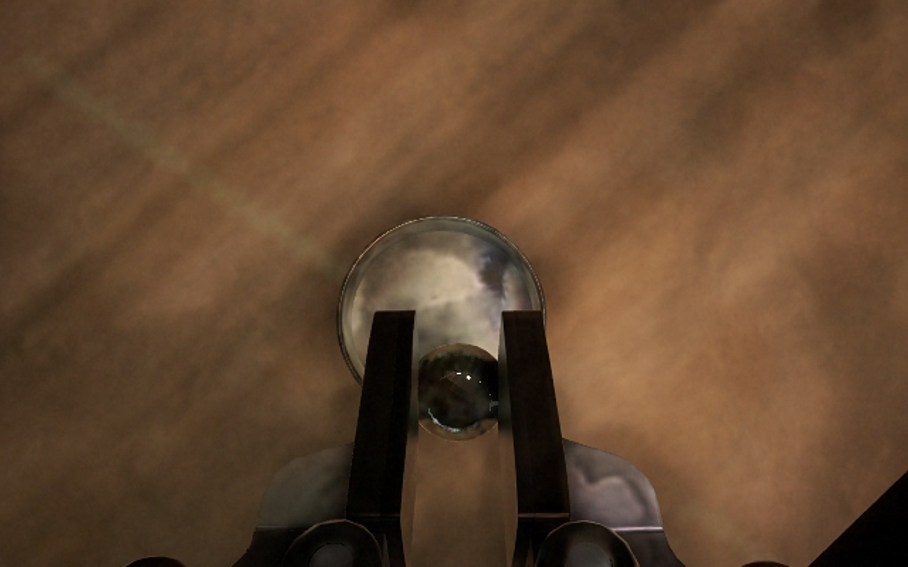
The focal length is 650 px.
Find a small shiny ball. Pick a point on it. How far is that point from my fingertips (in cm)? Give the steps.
Where the fingertips would meet: at (458, 350), depth ≈ 11.6 cm
Small shiny ball: at (456, 367), depth ≈ 11.4 cm
Ahead = object depth − fingertip depth = 11.4 − 11.6 = -0.2 cm
Right of the fingertips ≈ 0.0 cm
Down from the fingertips ≈ 0.3 cm
Straight-line distance = √(ahead² + right² + down²) = √((-0.2)² + 0.0² + 0.3²) = 0.4 cm
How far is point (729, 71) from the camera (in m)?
0.159
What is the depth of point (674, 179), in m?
0.156
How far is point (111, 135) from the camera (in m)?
0.158
